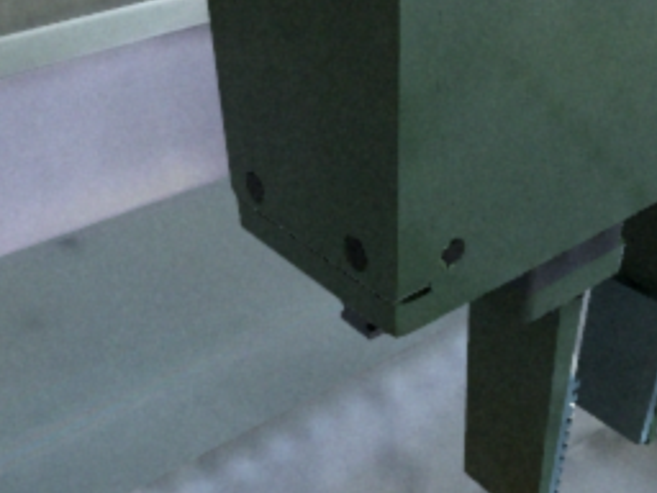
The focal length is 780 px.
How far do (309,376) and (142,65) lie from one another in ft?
4.674

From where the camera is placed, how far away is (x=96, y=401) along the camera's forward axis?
0.445 meters

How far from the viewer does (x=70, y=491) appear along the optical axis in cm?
38.1

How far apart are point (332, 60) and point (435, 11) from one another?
0.048ft

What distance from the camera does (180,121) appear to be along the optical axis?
1.826m

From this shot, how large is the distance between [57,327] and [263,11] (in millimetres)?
464

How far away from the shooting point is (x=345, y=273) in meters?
0.111

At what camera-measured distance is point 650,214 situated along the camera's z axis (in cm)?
18.5

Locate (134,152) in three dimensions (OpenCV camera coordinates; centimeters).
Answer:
(-44.5, -21.2, 177.9)

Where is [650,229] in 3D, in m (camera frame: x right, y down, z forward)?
(0.075, -0.004, 0.186)

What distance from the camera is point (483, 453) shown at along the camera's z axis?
0.634 ft

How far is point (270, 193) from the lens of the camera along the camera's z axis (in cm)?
12.1

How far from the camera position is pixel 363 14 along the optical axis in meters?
0.088

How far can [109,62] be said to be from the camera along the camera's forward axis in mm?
1681

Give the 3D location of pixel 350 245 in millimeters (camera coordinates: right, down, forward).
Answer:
(3, 0, 107)
